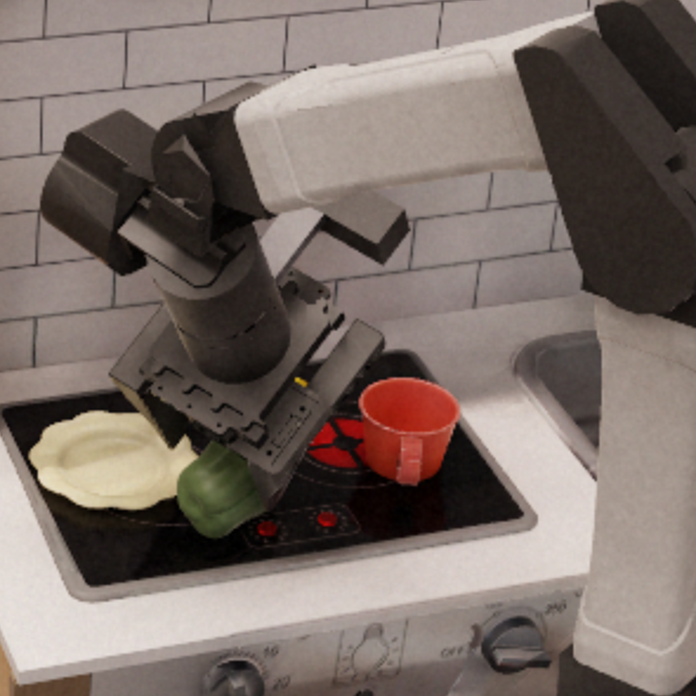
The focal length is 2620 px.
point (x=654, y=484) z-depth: 1.17 meters
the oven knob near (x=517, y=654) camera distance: 1.47 meters
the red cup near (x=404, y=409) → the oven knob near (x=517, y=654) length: 0.17 meters
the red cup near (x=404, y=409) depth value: 1.55 meters
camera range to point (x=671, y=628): 1.20 meters
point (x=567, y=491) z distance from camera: 1.54 meters
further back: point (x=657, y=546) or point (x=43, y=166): point (x=43, y=166)
